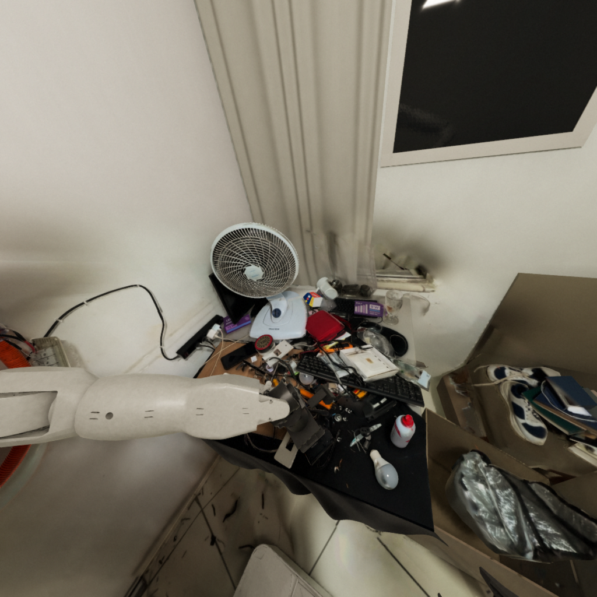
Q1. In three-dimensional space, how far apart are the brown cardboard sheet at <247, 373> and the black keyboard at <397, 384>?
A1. About 0.57 m

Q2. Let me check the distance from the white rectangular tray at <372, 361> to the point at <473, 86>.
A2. About 0.93 m

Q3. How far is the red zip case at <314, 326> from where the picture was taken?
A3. About 0.92 m

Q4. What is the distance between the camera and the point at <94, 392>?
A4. About 0.33 m

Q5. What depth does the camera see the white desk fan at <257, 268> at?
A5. About 0.74 m

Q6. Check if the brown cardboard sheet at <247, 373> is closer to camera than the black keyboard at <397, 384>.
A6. No

